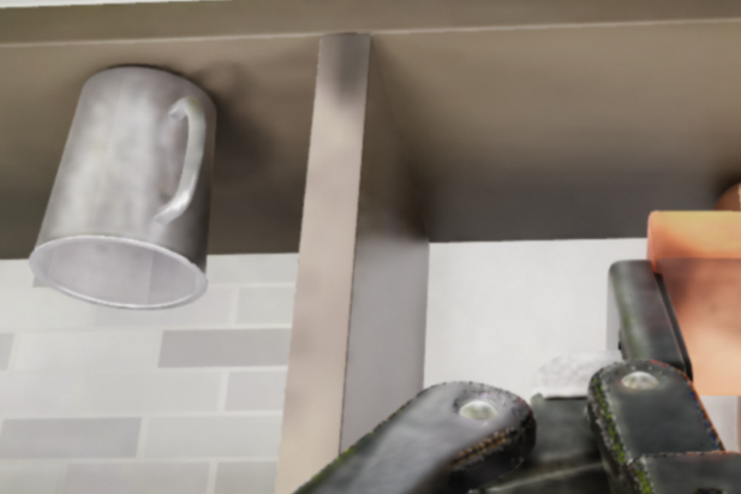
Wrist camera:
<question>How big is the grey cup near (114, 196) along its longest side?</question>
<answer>Approx. 5.9 centimetres.</answer>
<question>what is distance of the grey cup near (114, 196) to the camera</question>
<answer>Approx. 24.9 centimetres.</answer>
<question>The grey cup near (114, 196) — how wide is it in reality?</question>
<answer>Approx. 3.5 centimetres.</answer>
